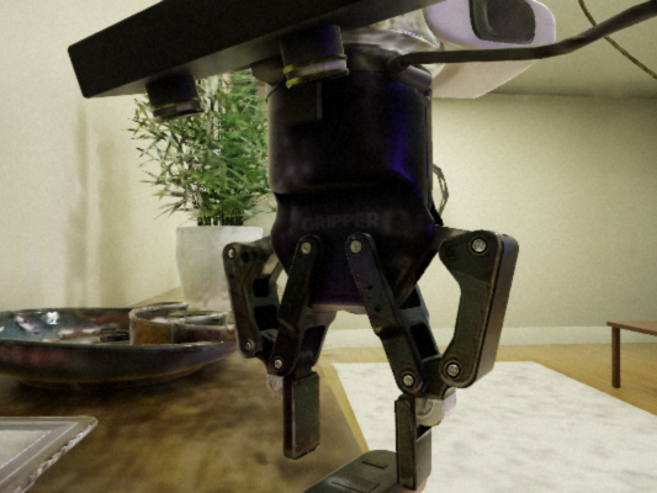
**Question:** Compute the depth of the bowl seen at column 190, row 344 in camera coordinates.
**Answer:** About 16 inches.

**Question:** Compute the depth of the potted plant seen at column 189, row 243 in camera coordinates.
**Answer:** About 35 inches.

**Question:** Compute the depth of the spot at column 121, row 233 in camera coordinates.
**Answer:** About 39 inches.

**Question:** Compute the depth of the spot at column 242, row 27 in camera coordinates.
**Answer:** About 5 inches.

**Question:** Compute the depth of the spot at column 418, row 407 in camera coordinates.
**Answer:** About 8 inches.

**Question:** Compute the depth of the spot at column 377, row 11 in camera coordinates.
**Answer:** About 5 inches.

**Question:** Find the depth of the spot at column 84, row 46.
**Answer:** About 7 inches.

**Question:** Which has the larger distance to the camera, the spot at column 128, row 105 or the spot at column 186, row 391?
**Answer:** The spot at column 128, row 105.

